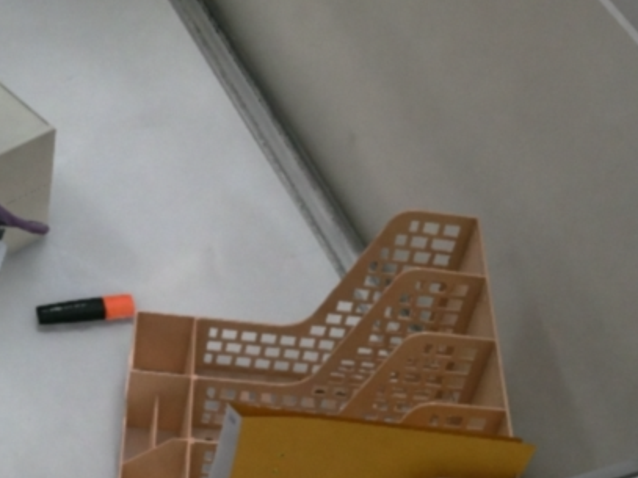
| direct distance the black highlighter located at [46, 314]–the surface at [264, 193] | 0.35 m. |
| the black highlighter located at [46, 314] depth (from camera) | 1.57 m. |
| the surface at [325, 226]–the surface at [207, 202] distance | 0.15 m. |
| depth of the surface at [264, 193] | 1.80 m. |
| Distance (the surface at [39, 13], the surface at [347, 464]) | 1.01 m. |
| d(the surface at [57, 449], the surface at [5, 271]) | 0.25 m. |
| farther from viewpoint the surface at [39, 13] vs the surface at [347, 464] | The surface at [39, 13]. |
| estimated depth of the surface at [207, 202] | 1.77 m. |
